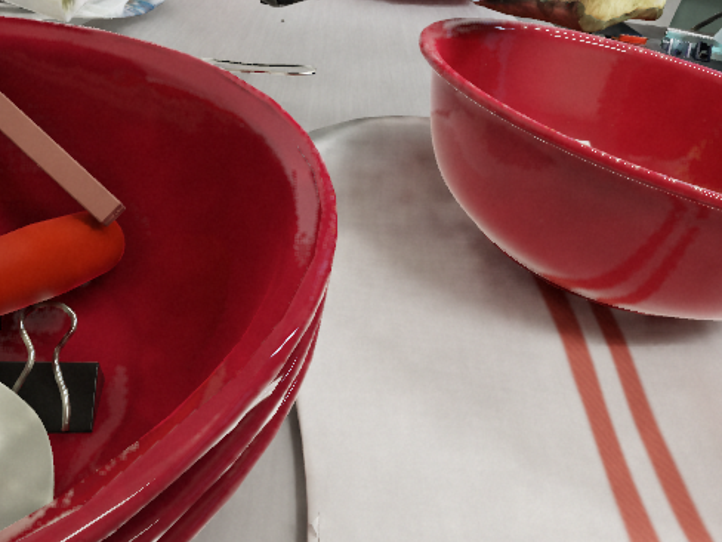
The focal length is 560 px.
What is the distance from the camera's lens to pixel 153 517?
0.057 metres

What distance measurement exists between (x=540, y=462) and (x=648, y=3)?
15.7 centimetres

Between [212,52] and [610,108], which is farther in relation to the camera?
[212,52]

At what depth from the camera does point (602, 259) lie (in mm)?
158

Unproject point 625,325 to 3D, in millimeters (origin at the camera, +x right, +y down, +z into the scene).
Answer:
(85, 17, 195)

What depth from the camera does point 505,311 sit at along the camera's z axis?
0.611ft

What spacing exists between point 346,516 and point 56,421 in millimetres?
64

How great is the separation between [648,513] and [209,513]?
121 millimetres

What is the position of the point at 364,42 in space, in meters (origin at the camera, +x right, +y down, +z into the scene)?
(0.002, -0.174, 0.425)

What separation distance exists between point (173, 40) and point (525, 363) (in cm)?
31.4

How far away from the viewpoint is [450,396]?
0.502ft

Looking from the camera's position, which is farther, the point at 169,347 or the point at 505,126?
the point at 505,126

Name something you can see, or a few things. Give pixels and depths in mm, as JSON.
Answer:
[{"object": "wooden peg", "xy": [79, 176], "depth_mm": 128}, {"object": "red bowl", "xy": [659, 139], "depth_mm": 263}]

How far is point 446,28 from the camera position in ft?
0.701

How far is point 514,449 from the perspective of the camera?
0.145 meters

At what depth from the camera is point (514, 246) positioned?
7.03 inches

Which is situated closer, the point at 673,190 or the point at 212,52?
the point at 673,190

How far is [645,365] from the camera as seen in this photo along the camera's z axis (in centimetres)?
18.5
